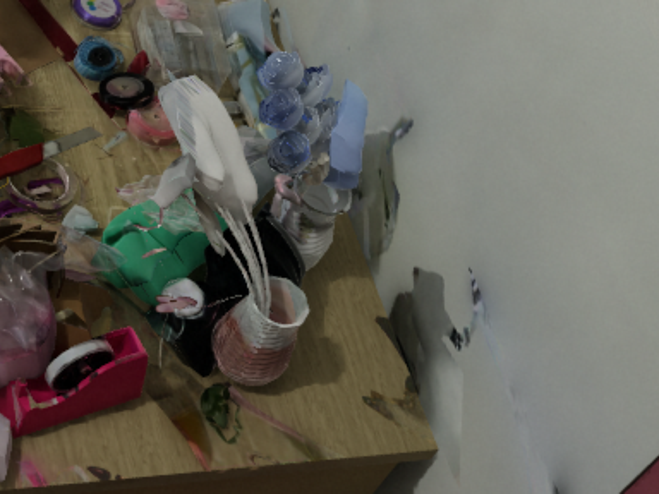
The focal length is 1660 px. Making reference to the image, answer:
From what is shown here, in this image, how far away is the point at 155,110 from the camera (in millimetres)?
2166

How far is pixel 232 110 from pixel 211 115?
42.2 centimetres

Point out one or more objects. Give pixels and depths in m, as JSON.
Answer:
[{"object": "clear bag", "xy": [4, 309], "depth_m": 1.788}, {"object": "hot pink tape holder", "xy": [105, 391], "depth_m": 1.847}, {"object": "blue rose bouquet", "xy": [320, 138], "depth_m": 1.965}]

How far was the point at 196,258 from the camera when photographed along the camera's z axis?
78.55 inches

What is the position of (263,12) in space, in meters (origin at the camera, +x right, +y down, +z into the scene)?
(-0.092, -0.326, 2.314)

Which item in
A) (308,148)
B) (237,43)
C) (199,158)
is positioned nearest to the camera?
(199,158)

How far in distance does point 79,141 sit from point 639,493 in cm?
80.4

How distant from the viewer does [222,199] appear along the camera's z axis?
1.82m

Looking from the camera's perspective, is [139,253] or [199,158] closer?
[199,158]

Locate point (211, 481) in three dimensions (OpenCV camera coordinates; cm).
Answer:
(-13.8, 27.6, 195.7)

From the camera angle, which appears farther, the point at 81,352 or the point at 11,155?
the point at 11,155

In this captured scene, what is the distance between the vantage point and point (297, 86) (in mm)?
1941

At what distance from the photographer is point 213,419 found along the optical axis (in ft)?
6.26

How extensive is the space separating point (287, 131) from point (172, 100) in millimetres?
178

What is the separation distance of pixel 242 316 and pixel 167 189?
235 millimetres

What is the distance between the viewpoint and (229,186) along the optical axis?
1.82m

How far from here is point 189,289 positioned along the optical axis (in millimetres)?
1973

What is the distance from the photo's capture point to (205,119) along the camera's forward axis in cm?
179.5
